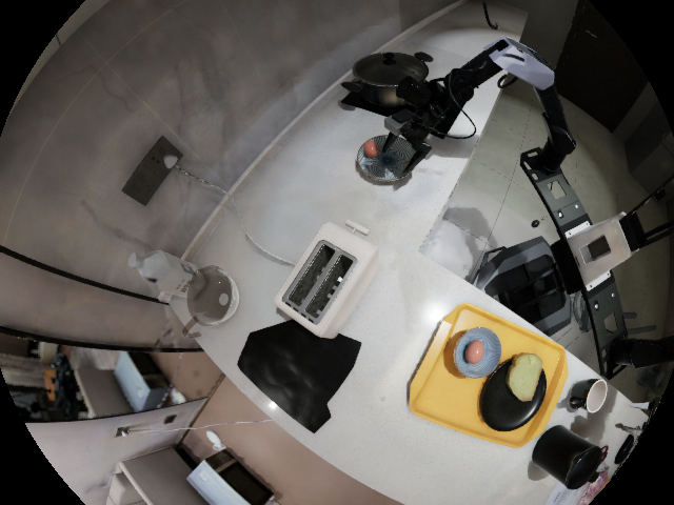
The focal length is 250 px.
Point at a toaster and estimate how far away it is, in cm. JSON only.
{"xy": [335, 255], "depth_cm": 47.4}
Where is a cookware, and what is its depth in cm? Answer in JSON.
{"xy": [382, 74], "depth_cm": 67.0}
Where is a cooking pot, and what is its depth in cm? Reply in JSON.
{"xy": [376, 96], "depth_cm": 73.8}
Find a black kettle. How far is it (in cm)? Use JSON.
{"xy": [550, 430], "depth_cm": 35.2}
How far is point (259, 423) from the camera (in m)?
1.290
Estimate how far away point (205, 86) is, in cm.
46.4
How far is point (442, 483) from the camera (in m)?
0.393
